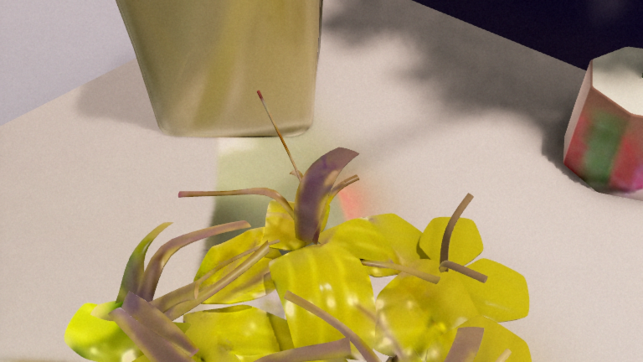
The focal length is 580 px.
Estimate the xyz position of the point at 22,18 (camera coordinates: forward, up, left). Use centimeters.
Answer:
(35.1, 9.9, 18.1)

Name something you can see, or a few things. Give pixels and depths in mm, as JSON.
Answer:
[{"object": "artificial yellow flowers", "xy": [440, 313], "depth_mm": 105}]

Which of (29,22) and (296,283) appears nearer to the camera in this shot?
(296,283)

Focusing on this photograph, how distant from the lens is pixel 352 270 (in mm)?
109

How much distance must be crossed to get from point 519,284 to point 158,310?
0.07 meters

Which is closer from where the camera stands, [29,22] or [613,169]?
[613,169]

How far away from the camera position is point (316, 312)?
0.253ft

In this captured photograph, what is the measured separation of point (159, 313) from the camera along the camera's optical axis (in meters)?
0.08

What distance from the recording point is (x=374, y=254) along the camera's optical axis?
0.12 m

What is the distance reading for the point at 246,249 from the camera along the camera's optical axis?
0.395 ft

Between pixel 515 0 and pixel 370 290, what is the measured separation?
0.72m

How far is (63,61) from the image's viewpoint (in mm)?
375

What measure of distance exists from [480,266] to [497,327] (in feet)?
0.05

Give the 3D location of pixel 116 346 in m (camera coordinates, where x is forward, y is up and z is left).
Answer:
(0.102, -0.029, 0.036)

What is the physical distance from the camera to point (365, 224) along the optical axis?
12.5 cm

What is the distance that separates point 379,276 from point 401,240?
0.01 m

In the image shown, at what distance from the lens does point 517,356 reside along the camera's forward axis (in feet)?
0.31

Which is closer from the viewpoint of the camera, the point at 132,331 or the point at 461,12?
the point at 132,331
